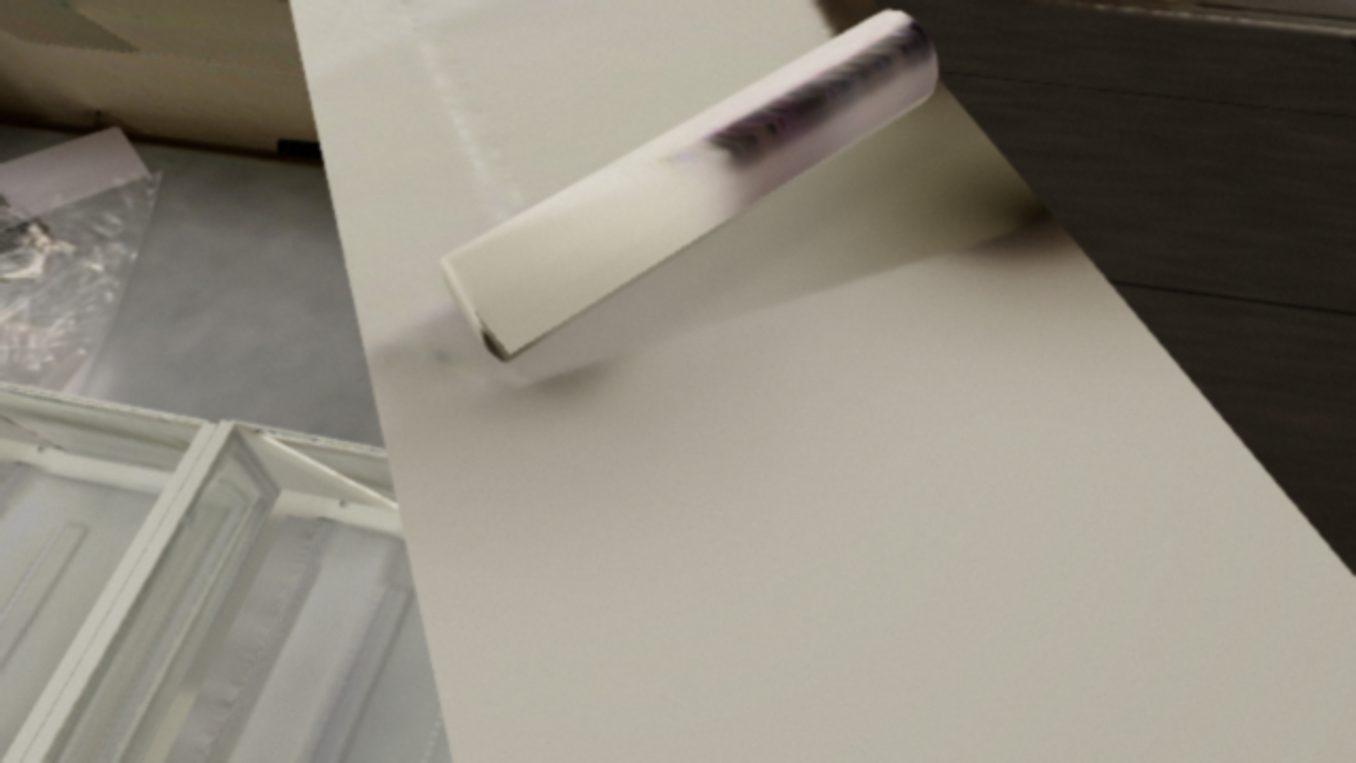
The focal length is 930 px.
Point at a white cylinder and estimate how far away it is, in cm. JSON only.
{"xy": [600, 225], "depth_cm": 39.3}
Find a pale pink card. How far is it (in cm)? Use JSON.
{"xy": [106, 166], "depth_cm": 94.9}
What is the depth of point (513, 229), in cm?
38.7
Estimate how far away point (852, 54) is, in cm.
45.2
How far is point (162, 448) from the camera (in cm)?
70.8
